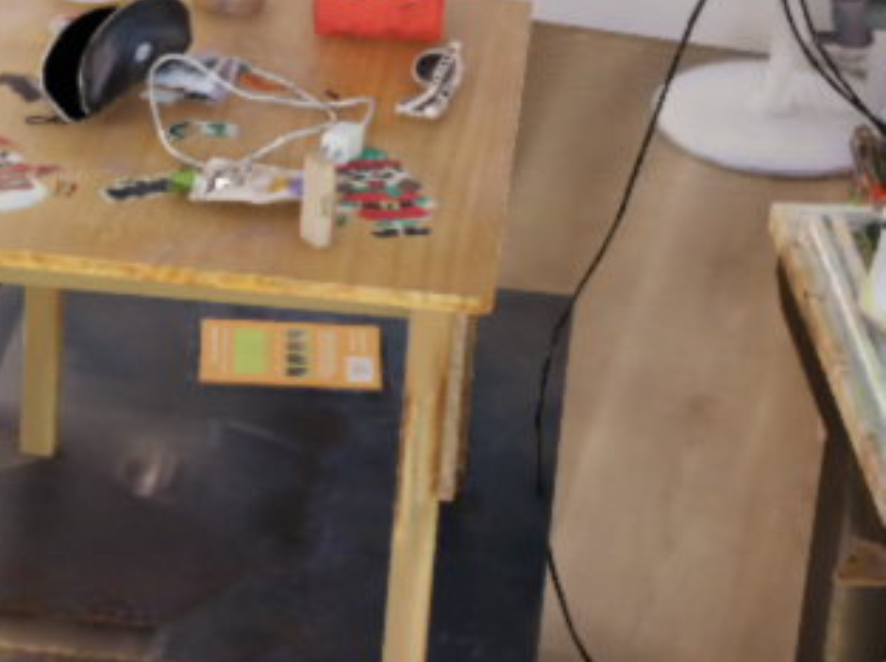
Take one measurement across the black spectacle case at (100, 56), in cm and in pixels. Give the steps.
Physical size ≈ 15.7 cm
Edge pixels: (42, 97), (180, 0)
Size in the image = sqrt((180 - 42)^2 + (97 - 0)^2) = 169 px
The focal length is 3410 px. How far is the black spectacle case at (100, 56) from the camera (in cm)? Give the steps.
Depth = focal length * physical size / size in the image = 3410 * 15.7 / 169 = 316.8 cm
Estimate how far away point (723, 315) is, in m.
4.675
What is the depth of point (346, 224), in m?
2.835
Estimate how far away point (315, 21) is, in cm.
316.3
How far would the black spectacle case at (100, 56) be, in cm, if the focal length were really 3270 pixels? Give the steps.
Depth = focal length * physical size / size in the image = 3270 * 15.7 / 169 = 303.8 cm
